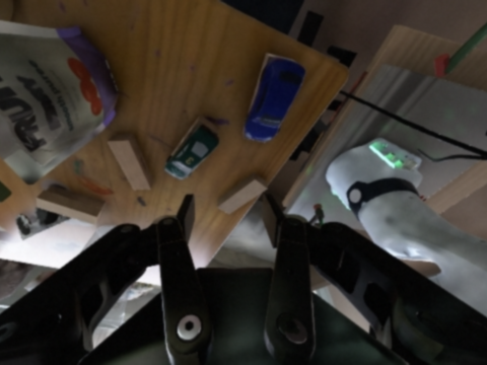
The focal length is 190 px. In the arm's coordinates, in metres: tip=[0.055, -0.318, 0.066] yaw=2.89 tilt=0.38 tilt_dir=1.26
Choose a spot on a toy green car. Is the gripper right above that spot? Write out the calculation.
Toy green car: at (199, 141)
Where the gripper would land: (228, 141)
Offset right in the image ≈ -0.029 m
Offset up in the image ≈ 0.017 m
Image right, in the arm's axes = (cos(yaw), sin(yaw)) = (cos(2.89), sin(2.89)) = (-0.969, 0.249)
Image up, in the arm's axes = (-sin(yaw), cos(yaw)) = (-0.249, -0.969)
Move = offset right * image right + offset up * image up = -0.029 * (-0.969, 0.249) + 0.017 * (-0.249, -0.969) = (0.024, -0.024) m
Target = tip + move = (0.055, -0.318) + (0.024, -0.024) = (0.079, -0.342) m
Distance to move = sqrt(0.024^2 + (-0.024)^2) = 0.034 m
Lined up (within 0.02 m)? 0.034 >= 0.02, so no
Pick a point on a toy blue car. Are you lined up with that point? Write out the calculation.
Toy blue car: at (270, 108)
Where the gripper would land: (228, 141)
Offset right in the image ≈ 0.033 m
Offset up in the image ≈ 0.052 m
Image right, in the arm's axes = (cos(yaw), sin(yaw)) = (cos(2.89), sin(2.89)) = (-0.969, 0.249)
Image up, in the arm's axes = (-sin(yaw), cos(yaw)) = (-0.249, -0.969)
Move = offset right * image right + offset up * image up = 0.033 * (-0.969, 0.249) + 0.052 * (-0.249, -0.969) = (-0.045, -0.042) m
Target = tip + move = (0.055, -0.318) + (-0.045, -0.042) = (0.010, -0.360) m
Distance to move = sqrt((-0.045)^2 + (-0.042)^2) = 0.062 m
Lined up (within 0.02 m)? 0.062 >= 0.02, so no
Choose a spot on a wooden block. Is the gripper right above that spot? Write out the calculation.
Wooden block: at (65, 193)
Where the gripper would land: (228, 141)
Offset right in the image ≈ -0.238 m
Offset up in the image ≈ -0.087 m
Image right, in the arm's axes = (cos(yaw), sin(yaw)) = (cos(2.89), sin(2.89)) = (-0.969, 0.249)
Image up, in the arm's axes = (-sin(yaw), cos(yaw)) = (-0.249, -0.969)
Move = offset right * image right + offset up * image up = -0.238 * (-0.969, 0.249) + (-0.087) * (-0.249, -0.969) = (0.252, 0.025) m
Target = tip + move = (0.055, -0.318) + (0.252, 0.025) = (0.307, -0.293) m
Distance to move = sqrt(0.252^2 + 0.025^2) = 0.253 m
Lined up (within 0.02 m)? 0.253 >= 0.02, so no
